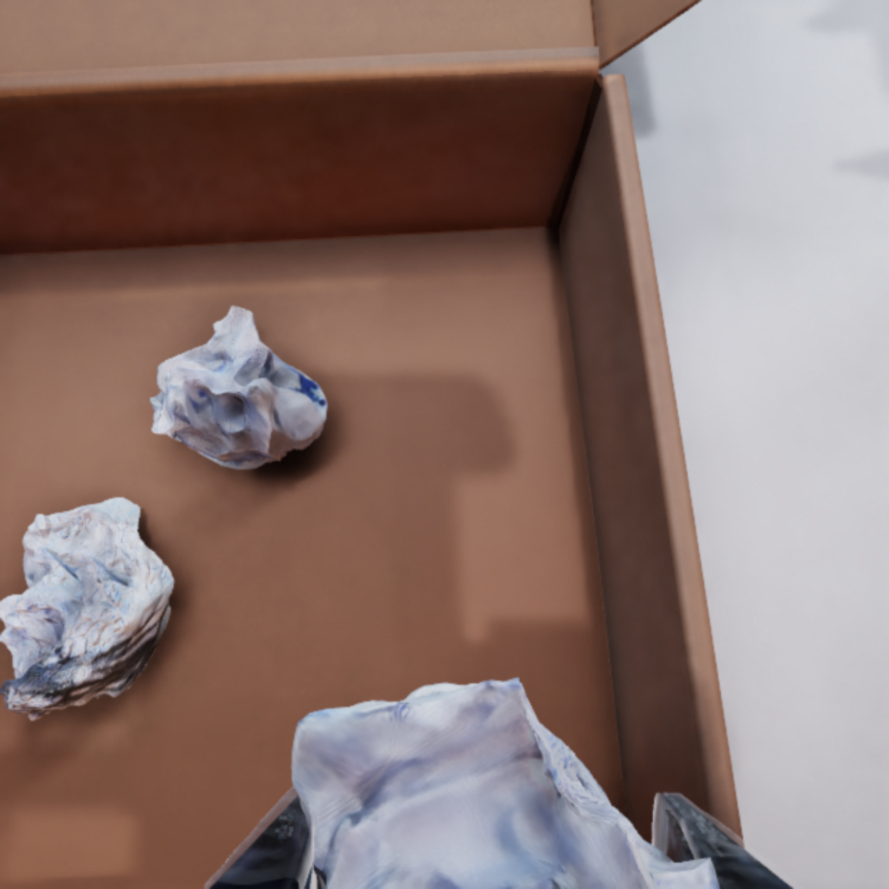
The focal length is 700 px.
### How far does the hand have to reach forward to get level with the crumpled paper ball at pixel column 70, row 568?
About 9.6 centimeters.

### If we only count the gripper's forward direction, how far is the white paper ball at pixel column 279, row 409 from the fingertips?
10.5 centimeters forward.

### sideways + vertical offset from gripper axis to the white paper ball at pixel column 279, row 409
4.8 centimeters to the left and 3.6 centimeters up to line up with the white paper ball at pixel column 279, row 409.

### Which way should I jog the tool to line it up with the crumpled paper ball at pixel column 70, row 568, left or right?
Going by the photo, left.

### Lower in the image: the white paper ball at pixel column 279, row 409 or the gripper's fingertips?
The gripper's fingertips are lower in the image.

